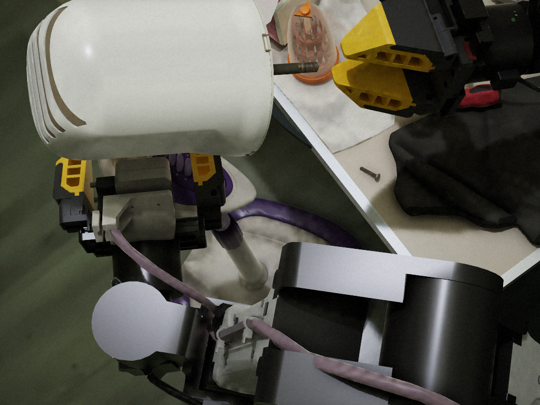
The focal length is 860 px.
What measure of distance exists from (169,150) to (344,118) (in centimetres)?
33.7

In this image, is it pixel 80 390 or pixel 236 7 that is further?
pixel 80 390

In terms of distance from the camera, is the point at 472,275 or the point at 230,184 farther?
the point at 230,184

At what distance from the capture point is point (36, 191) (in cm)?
151.3

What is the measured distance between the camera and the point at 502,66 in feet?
2.10

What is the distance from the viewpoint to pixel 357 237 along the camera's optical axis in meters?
1.42

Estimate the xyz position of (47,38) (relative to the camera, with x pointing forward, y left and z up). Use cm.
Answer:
(53.2, 13.8, 10.2)

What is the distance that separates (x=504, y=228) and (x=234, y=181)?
11.20 inches

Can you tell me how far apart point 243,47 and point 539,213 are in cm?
41.1

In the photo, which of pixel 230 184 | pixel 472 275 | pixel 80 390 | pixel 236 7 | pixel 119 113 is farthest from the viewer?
pixel 80 390

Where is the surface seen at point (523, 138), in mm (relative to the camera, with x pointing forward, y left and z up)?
(859, -254, 64)

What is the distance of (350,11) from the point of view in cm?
92.9

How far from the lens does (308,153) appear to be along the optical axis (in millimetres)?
1471

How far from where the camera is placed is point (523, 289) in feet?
4.46

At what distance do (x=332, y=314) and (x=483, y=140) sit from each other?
0.43 meters

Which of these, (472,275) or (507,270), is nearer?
(472,275)

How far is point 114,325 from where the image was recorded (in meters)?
0.61

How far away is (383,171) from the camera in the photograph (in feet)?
2.88

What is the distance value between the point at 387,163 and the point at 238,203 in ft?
0.55

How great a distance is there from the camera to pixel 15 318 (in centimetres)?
144.9

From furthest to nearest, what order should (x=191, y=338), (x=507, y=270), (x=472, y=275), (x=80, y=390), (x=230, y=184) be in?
(x=80, y=390) > (x=230, y=184) > (x=507, y=270) > (x=191, y=338) > (x=472, y=275)

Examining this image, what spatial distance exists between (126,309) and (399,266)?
23.0 cm

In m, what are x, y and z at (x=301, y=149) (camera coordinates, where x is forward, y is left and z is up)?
(1.474, -0.054, 0.091)
